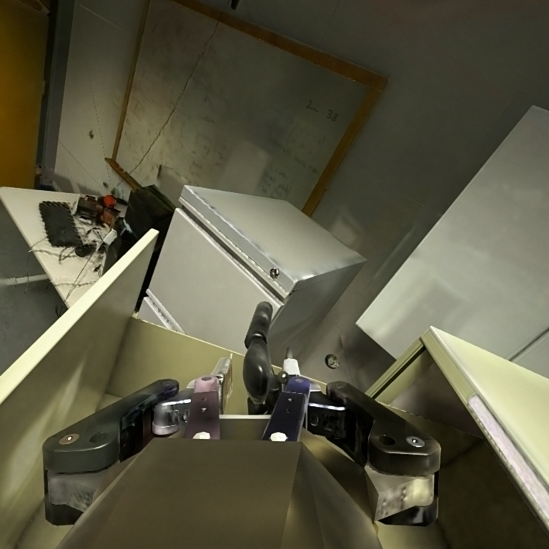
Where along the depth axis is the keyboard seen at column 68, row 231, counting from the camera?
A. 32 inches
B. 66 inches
B

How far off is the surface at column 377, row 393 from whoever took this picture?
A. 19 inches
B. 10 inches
A

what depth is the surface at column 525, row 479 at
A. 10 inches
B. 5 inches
A

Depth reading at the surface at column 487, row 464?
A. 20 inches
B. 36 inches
A

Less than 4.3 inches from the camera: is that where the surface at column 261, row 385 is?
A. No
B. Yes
A

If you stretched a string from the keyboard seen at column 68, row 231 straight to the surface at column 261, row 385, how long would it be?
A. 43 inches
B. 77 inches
B

